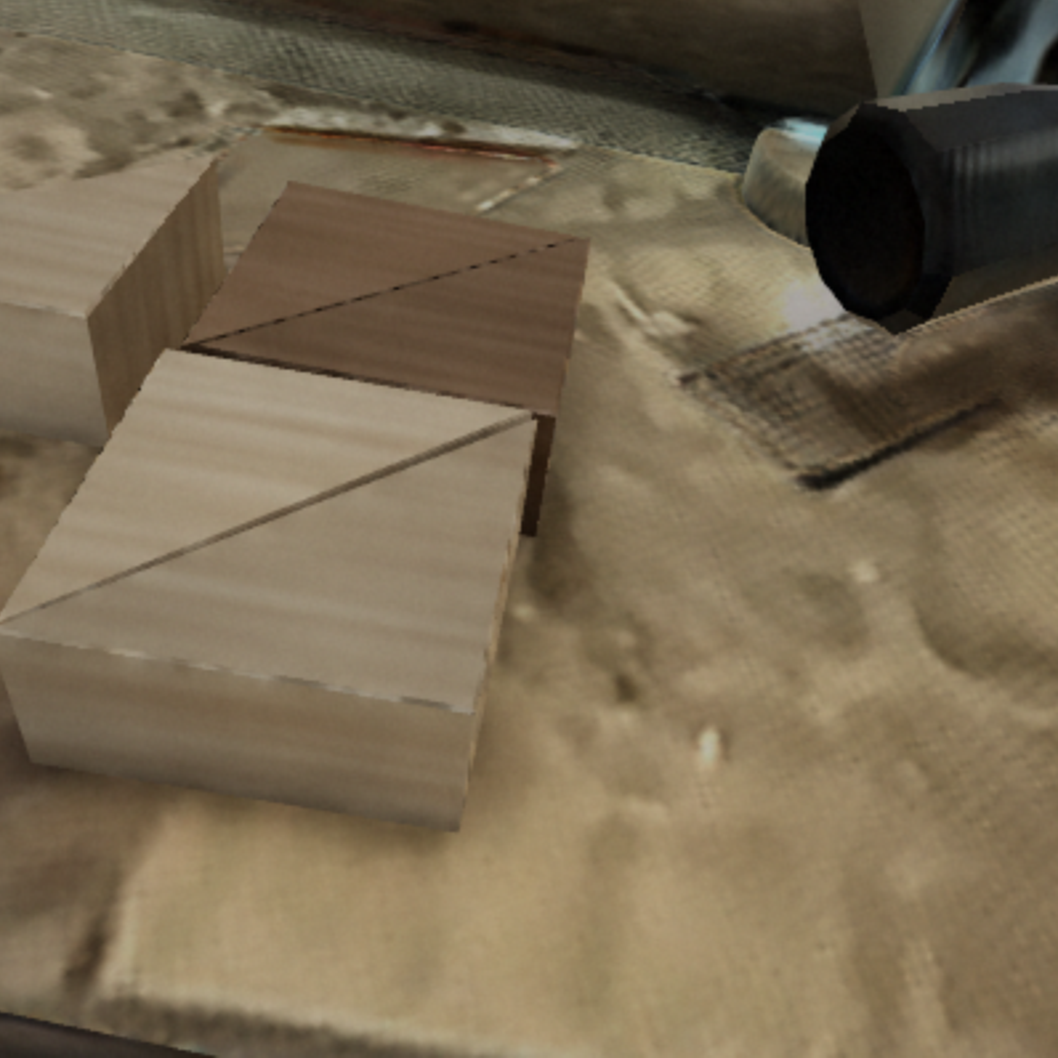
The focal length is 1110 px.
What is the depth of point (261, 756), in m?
0.123
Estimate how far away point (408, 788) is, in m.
0.125
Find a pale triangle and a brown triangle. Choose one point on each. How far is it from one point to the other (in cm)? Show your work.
Pale triangle: at (360, 705), depth ≈ 11.5 cm
Brown triangle: at (525, 336), depth ≈ 16.3 cm
Offset across the image ≈ 4.9 cm
Depth offset = 16.3 − 11.5 = 4.8 cm
Straight-line distance = √(offset across the image² + depth offset²) = √(4.9² + 4.8²) = 6.9 cm
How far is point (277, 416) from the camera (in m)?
0.142
